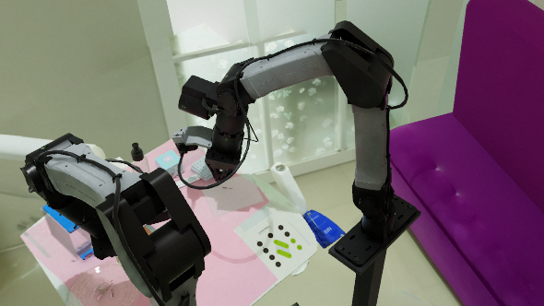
1. please estimate depth for the surface at (372, 233)
(A) 3.16m
(B) 0.76m
(C) 1.23m
(D) 1.97m
C
2. please estimate depth for the clear rectangular plate located at (235, 199)
(A) 2.29m
(B) 1.33m
B
3. please estimate depth for the white elongated container located at (296, 198)
(A) 1.41m
(B) 2.24m
A
4. please estimate depth for the clear round dish located at (82, 284)
(A) 1.17m
(B) 0.81m
(C) 0.56m
A
5. please estimate depth for the surface at (189, 89)
(A) 0.58m
(B) 1.16m
(C) 0.82m
(D) 1.62m
B
6. please estimate depth for the surface at (370, 285)
(A) 1.35m
(B) 10.37m
(C) 5.25m
(D) 2.66m
A
